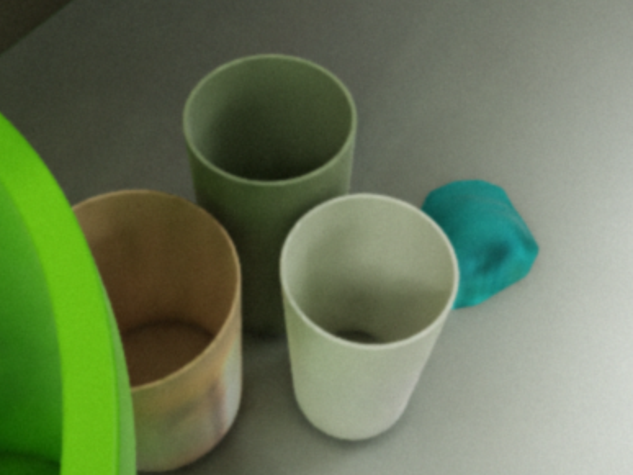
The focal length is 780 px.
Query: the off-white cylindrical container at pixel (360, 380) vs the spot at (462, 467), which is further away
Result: spot at (462, 467)
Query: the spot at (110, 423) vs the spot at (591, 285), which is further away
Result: spot at (591, 285)
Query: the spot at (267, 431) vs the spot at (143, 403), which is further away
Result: spot at (267, 431)
